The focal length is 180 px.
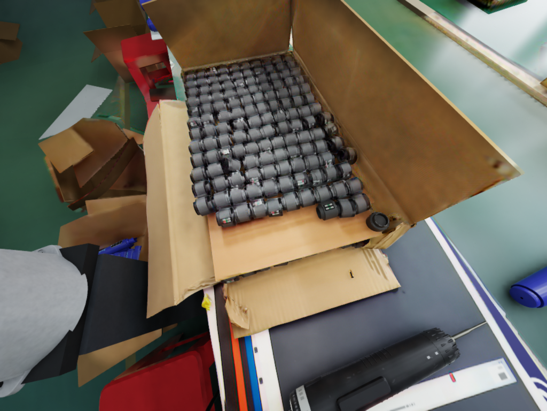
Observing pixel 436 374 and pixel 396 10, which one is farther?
pixel 396 10

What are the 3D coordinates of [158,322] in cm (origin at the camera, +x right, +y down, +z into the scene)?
(-25.7, 26.3, 41.4)

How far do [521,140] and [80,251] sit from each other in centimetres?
85.2

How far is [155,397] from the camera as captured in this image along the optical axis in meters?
0.471

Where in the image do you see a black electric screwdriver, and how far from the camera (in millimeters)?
(405, 356), 212 millimeters

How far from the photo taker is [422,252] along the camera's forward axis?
290 millimetres

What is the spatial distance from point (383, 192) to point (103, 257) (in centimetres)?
46.4

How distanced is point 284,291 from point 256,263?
0.203 ft

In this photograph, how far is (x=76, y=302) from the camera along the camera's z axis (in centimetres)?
26.0

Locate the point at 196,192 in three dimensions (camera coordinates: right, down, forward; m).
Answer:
(-0.117, -0.020, 0.281)

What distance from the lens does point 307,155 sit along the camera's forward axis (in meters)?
0.310

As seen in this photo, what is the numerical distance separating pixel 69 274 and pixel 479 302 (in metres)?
0.586

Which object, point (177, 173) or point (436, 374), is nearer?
point (436, 374)

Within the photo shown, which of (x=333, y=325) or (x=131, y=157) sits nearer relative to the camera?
(x=333, y=325)

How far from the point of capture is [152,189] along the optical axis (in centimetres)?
40.6

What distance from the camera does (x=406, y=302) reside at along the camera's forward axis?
0.264 meters

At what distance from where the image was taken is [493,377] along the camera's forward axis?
22.7 cm

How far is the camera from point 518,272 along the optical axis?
0.284 metres

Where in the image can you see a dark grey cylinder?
(306, 199)
